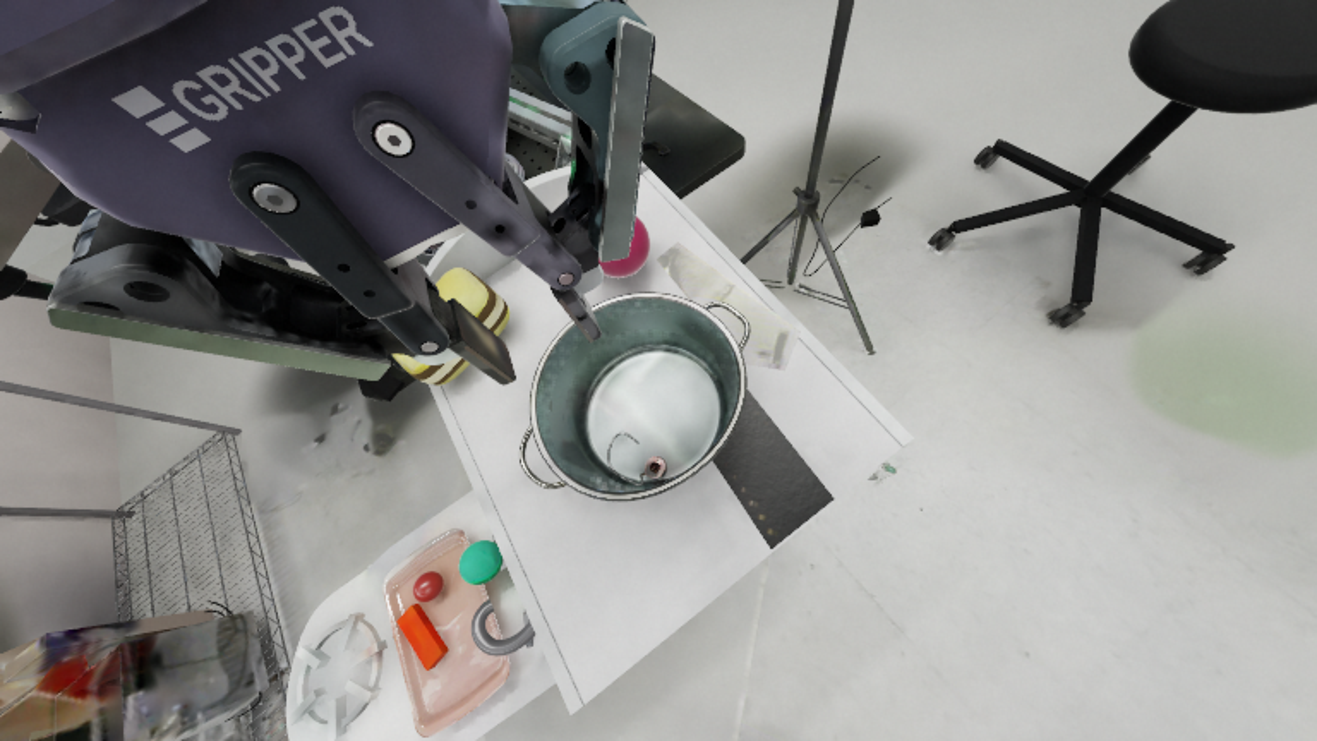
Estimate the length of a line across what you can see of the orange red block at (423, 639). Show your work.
True span ~ 9.0 cm
Opposite edges: (405, 610), (438, 662)
Apparent span = sqrt((438 - 405)**2 + (662 - 610)**2) = 62 px
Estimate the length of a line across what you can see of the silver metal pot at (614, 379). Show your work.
True span ~ 12.2 cm
Opposite edges: (620, 502), (653, 291)
Apparent span = sqrt((653 - 620)**2 + (502 - 291)**2) = 214 px
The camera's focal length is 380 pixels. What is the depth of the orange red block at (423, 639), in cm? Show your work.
Distance = focal length * true span / apparent span = 380 * 9.0 / 62 = 55.2 cm
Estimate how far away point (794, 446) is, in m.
0.23
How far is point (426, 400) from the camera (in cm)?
134.0
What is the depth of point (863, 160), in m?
1.36
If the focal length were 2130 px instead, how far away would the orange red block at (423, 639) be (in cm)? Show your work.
Distance = focal length * true span / apparent span = 2130 * 9.0 / 62 = 309.2 cm
